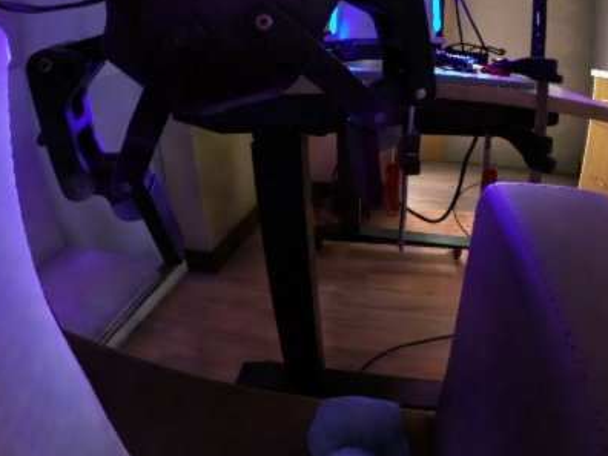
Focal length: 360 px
So how far away from us is the crumpled rag at pixel (355, 433) in this picture?
Roughly 0.25 metres.
So how far away from us is point (501, 88) in this picture?
Roughly 0.37 metres.
So how far away from us is point (508, 247) in this picture?
Roughly 0.13 metres.
So how far away from us is point (191, 132) in this picture?
Roughly 1.16 metres.
So how far away from us is point (188, 399) in this picture?
Roughly 0.35 metres.
